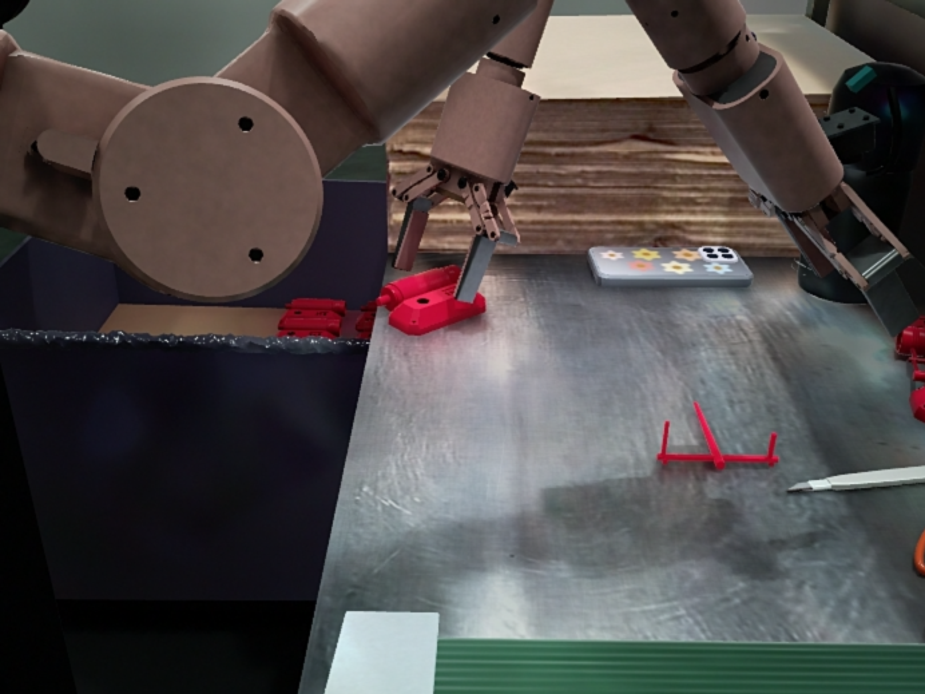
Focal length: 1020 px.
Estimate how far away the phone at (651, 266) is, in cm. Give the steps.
Real size ~ 16.1 cm
Opposite edges: (590, 266), (747, 266)
Size in the image = 747 - 590 = 157 px
Distance from the camera = focal length * real size / size in the image = 1020 * 16.1 / 157 = 104.6 cm
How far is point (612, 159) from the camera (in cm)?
102.8
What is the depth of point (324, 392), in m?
1.094
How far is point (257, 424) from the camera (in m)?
1.110
